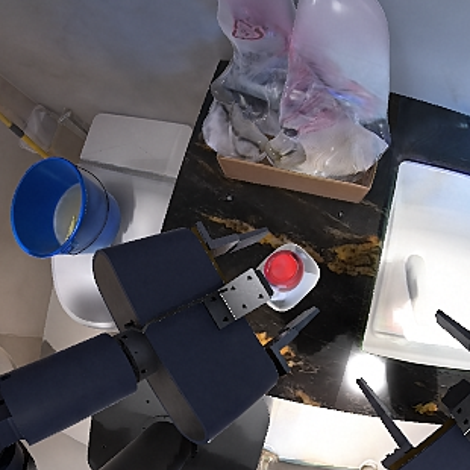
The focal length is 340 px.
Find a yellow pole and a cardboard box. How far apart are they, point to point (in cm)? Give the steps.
Yellow pole: at (14, 128), depth ≈ 90.0 cm
Cardboard box: at (302, 184), depth ≈ 52.4 cm
Gap in the image plane ≈ 91.3 cm
Depth gap = 90.0 − 52.4 = 37.6 cm
Distance = √(gap in the image plane² + depth gap²) = √(91.3² + 37.6²) = 98.7 cm
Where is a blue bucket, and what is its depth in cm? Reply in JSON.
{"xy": [49, 226], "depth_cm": 90.0}
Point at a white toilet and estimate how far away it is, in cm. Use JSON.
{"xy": [137, 153], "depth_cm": 101.9}
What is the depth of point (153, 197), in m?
0.99
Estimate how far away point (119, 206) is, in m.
0.99
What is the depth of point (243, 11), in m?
0.35
